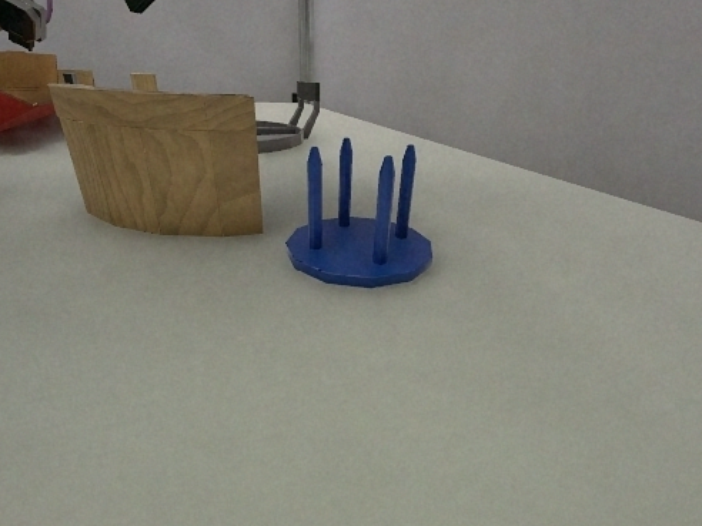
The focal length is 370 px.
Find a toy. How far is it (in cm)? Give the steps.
Pixel: (179, 158)
Endpoints: (152, 233), (159, 91)
Span in pixels = √((159 − 152)² + (233 − 91)²) = 142 px
Real span ≈ 5.2 cm
Distance from the camera = focal length × real span ÷ span in pixels = 370 × 5.2 ÷ 142 = 13.5 cm
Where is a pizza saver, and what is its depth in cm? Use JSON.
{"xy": [316, 245], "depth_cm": 12.5}
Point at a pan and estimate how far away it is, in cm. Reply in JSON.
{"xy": [267, 130], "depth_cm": 36.6}
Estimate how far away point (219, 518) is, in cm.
5.3
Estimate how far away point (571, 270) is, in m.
0.130
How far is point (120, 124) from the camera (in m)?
0.125
